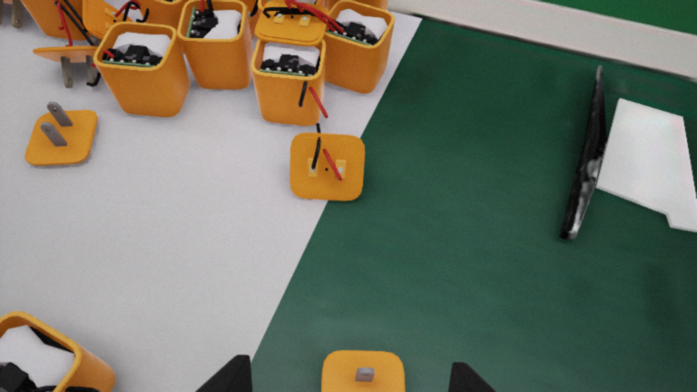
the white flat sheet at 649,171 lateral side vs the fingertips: Right.
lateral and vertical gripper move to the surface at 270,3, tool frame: Left 43 mm, up 76 mm.
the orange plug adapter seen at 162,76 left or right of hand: Left.
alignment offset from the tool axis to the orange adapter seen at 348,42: Left 3 mm, up 59 mm.
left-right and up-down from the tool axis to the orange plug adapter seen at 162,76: Left 91 mm, up 45 mm.
